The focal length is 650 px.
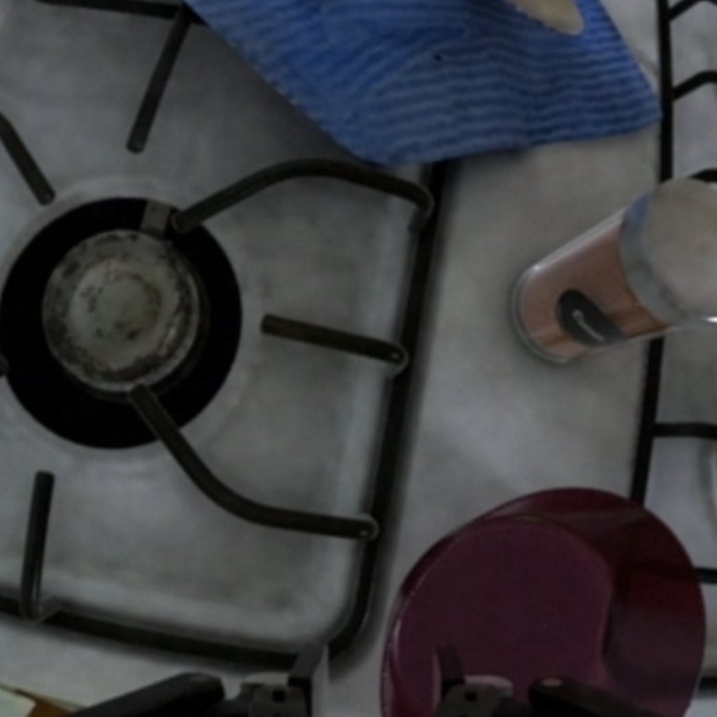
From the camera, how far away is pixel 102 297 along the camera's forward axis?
228 millimetres

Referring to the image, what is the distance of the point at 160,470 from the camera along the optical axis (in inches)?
9.36

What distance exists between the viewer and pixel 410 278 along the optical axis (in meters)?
0.242

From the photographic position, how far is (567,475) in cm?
24.1

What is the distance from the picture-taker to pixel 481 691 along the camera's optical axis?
0.448ft

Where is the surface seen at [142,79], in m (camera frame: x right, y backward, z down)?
(-0.097, -0.259, -0.124)

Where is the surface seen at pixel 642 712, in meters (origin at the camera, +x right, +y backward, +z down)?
(0.058, -0.111, 0.073)

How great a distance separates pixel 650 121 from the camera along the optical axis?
0.270 metres

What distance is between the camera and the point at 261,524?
0.630 feet

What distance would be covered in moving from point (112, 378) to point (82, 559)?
72mm

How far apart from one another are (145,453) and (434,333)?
0.118 metres

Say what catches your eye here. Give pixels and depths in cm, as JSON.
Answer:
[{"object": "stove grate", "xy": [665, 156], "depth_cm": 27.3}]

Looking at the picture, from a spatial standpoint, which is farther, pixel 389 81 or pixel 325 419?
pixel 325 419

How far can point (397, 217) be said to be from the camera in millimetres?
262

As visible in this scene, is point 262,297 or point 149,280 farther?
point 262,297

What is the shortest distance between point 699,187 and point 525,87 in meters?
0.118

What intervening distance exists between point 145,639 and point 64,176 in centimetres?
18.6
